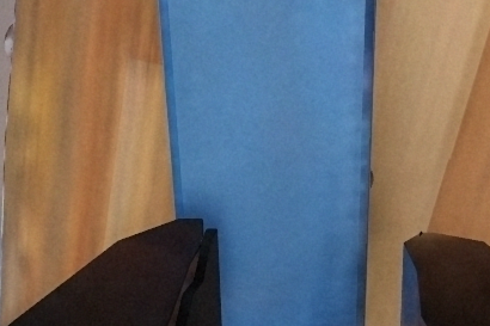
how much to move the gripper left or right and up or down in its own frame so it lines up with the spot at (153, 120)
3.0 cm left and 1.4 cm up.
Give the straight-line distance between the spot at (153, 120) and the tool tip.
5.6 cm.
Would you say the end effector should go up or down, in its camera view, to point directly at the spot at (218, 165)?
Up.
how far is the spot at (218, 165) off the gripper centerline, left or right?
1.4 cm left.
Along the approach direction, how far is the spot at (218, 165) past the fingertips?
1.6 cm.
